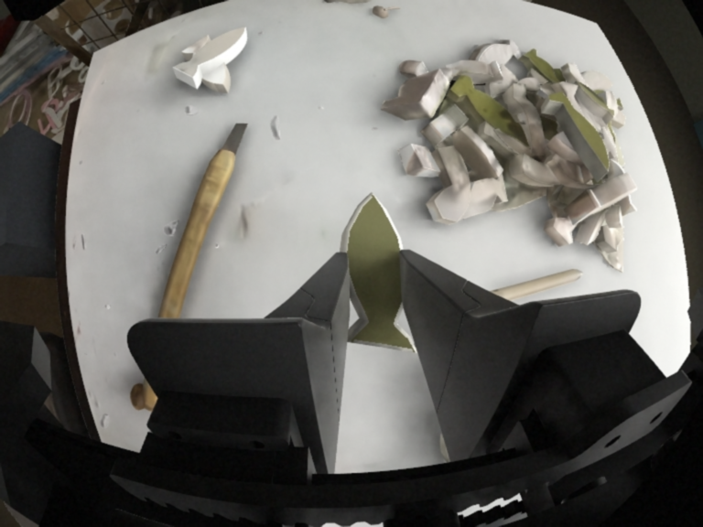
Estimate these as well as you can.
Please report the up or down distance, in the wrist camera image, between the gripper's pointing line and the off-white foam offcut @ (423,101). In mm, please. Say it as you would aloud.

Sixty millimetres up.

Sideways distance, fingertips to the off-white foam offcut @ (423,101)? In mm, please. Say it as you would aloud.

Thirty-nine millimetres to the right.

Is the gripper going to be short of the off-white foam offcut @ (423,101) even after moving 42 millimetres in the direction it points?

Yes.

